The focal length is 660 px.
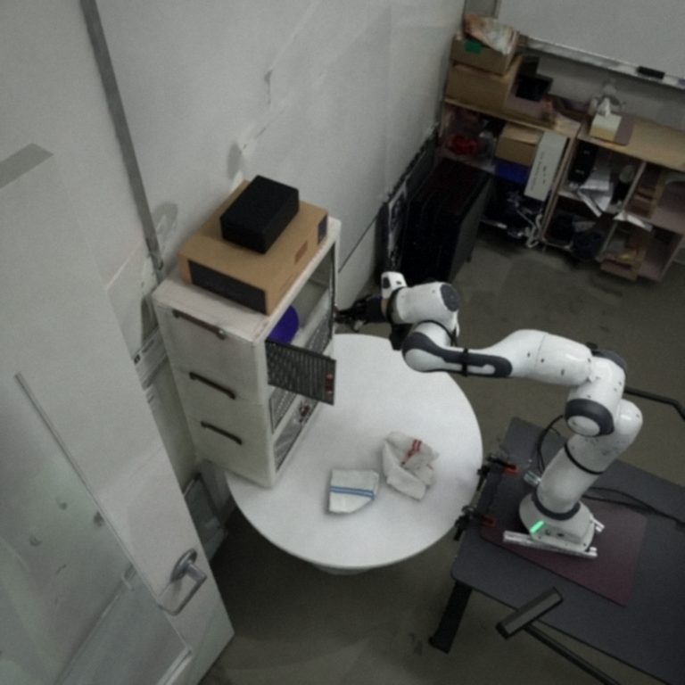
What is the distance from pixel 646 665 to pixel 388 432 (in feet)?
3.37

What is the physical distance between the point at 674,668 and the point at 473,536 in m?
0.64

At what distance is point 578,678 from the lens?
255.7cm

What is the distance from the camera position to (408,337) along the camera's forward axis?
1.55m

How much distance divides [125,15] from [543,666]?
2599 mm

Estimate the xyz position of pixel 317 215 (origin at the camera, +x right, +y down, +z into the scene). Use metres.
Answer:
(-0.062, -0.321, 1.664)

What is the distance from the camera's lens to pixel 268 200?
1579mm

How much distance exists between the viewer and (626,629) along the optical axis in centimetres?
188.5

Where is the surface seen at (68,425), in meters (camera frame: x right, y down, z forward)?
(-0.444, 0.135, 1.067)

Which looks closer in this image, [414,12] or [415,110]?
[414,12]

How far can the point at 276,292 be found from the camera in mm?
1561

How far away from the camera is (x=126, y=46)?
1.24 metres

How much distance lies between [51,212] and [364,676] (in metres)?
2.28

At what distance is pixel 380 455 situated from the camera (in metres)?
2.28

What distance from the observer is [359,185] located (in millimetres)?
2838

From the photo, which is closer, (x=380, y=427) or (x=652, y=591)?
(x=652, y=591)

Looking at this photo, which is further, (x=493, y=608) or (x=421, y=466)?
(x=493, y=608)

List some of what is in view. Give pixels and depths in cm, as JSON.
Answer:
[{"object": "cardboard box", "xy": [257, 283], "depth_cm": 151.9}, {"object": "cabinet tier", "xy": [214, 402], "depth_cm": 188.7}, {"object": "black case", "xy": [263, 201], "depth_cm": 157.6}, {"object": "white towel", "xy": [413, 468], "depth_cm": 221.0}]
